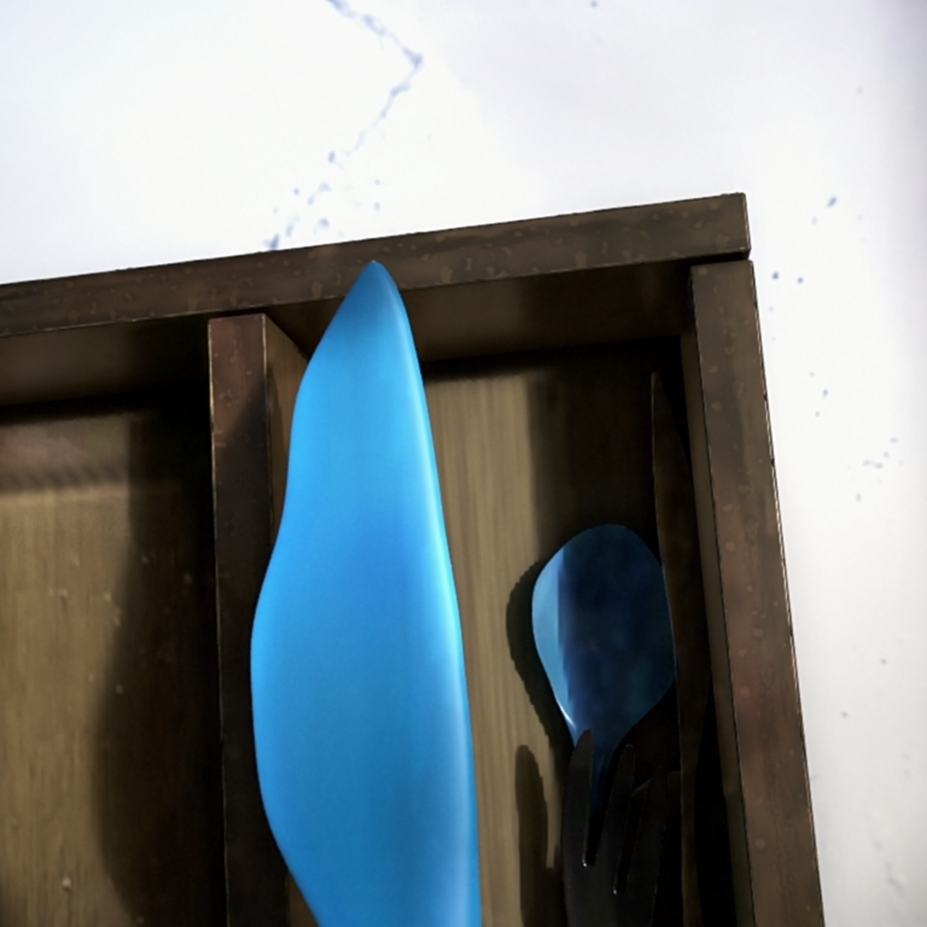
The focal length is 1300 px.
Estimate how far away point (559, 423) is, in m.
0.223
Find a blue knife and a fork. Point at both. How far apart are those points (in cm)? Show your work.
Blue knife: at (359, 429), depth ≈ 15.6 cm
Fork: at (612, 909), depth ≈ 19.7 cm
Gap across the image ≈ 8.1 cm
Depth gap = 19.7 - 15.6 = 4.1 cm
Distance = √(gap across the image² + depth gap²) = √(8.1² + 4.1²) = 9.1 cm
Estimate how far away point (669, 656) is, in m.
0.210
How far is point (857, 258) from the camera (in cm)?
22.4
